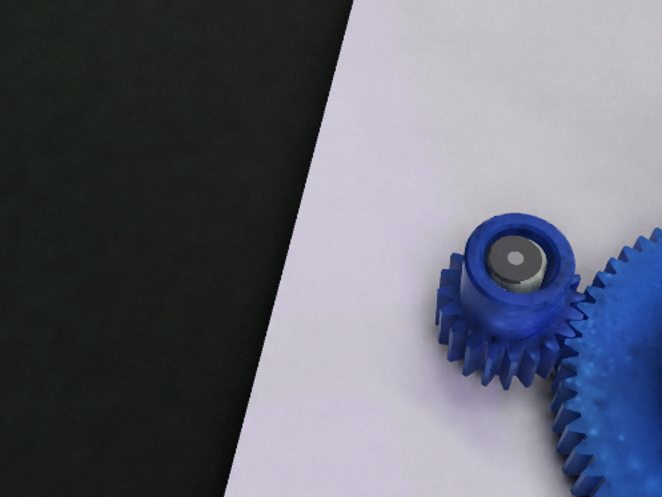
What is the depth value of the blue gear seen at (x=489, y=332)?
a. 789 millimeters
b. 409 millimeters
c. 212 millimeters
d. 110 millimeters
d. 110 millimeters
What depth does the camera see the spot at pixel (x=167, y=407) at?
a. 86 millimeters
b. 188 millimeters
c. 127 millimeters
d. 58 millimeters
c. 127 millimeters
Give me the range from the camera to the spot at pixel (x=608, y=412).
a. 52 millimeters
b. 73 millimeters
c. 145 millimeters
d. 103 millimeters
d. 103 millimeters
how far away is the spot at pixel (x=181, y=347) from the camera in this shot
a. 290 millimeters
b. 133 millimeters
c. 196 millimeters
b. 133 millimeters
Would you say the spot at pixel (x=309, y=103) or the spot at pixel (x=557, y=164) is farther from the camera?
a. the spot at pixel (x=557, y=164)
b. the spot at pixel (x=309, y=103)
b. the spot at pixel (x=309, y=103)
